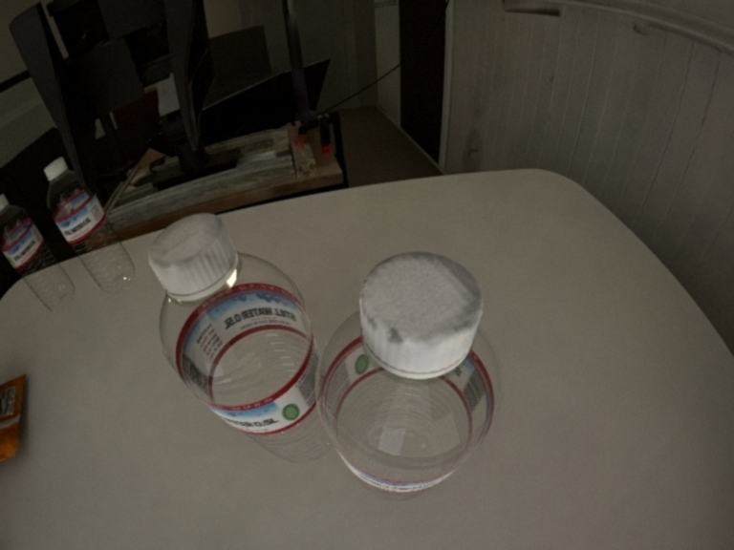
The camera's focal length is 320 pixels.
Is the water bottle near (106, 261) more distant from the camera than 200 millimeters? Yes.
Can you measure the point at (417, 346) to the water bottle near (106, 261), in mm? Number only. 420
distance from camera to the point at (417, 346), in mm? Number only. 61
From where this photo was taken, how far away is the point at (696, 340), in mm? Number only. 242
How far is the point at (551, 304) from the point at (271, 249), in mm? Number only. 336
